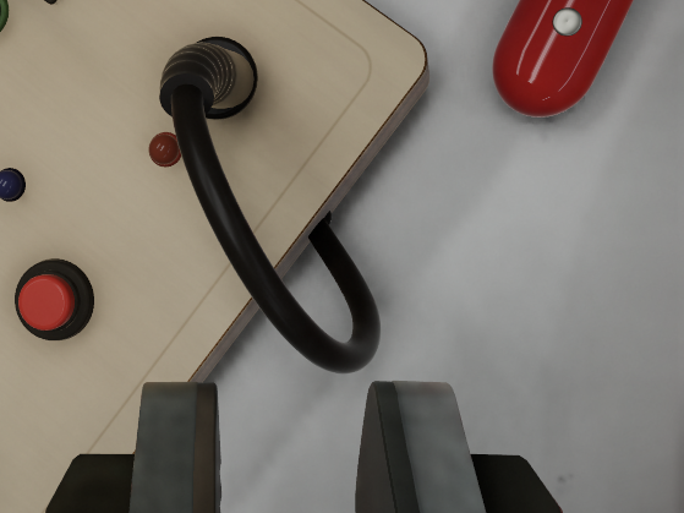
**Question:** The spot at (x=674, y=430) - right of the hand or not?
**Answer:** yes

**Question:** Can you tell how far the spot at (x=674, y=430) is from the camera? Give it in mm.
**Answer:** The camera is 190 millimetres from the spot at (x=674, y=430).

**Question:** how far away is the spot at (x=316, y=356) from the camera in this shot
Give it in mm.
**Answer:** I'd estimate 141 millimetres.

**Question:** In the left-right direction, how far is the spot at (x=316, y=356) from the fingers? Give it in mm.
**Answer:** From here, 7 millimetres right.

